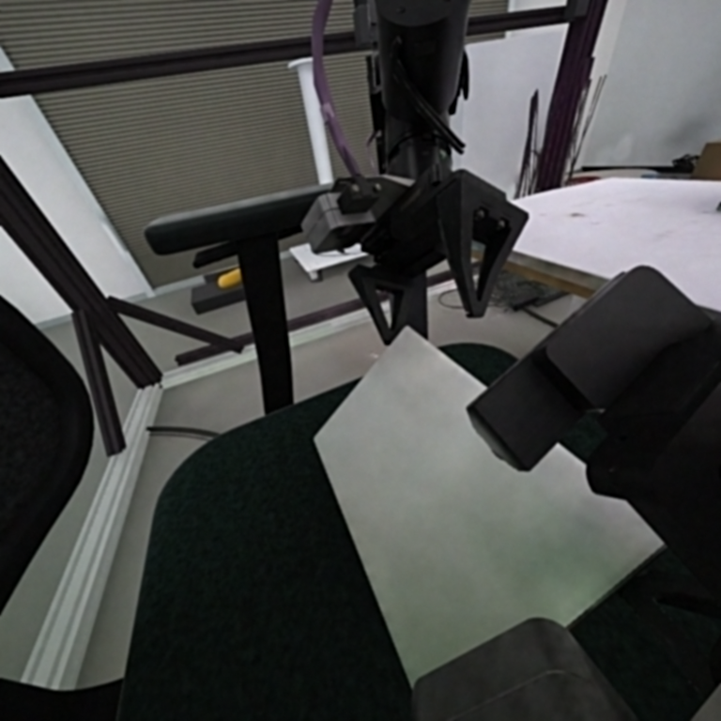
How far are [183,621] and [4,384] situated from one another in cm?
24.7

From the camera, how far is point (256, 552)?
0.885 ft

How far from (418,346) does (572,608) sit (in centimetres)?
17.3

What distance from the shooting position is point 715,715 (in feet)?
0.121

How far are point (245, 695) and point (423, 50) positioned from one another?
43.2cm

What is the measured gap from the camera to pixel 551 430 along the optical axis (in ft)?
0.242

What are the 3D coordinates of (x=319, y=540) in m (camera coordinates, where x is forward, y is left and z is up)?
(0.270, 0.038, -0.167)

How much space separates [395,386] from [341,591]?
6.80 inches

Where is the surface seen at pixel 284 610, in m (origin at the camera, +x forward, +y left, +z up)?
(0.232, 0.060, -0.200)

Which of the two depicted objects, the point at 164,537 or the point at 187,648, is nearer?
the point at 187,648

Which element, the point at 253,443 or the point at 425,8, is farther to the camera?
the point at 253,443

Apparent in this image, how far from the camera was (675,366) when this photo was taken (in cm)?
6.4

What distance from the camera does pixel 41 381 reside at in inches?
10.70

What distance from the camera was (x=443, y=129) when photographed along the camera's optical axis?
0.221 metres

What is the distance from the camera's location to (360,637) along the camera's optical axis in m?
0.213

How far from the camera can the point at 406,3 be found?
168 mm

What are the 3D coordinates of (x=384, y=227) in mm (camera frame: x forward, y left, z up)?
(249, -21, 114)

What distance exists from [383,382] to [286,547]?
0.584 feet

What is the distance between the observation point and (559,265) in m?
0.381

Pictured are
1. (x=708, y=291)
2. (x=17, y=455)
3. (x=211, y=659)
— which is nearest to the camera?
(x=211, y=659)

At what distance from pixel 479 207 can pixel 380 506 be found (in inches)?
8.20

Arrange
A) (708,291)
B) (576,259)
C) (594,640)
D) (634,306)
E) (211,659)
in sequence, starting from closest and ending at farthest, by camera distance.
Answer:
(634,306), (594,640), (211,659), (708,291), (576,259)

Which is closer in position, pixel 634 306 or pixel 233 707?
pixel 634 306
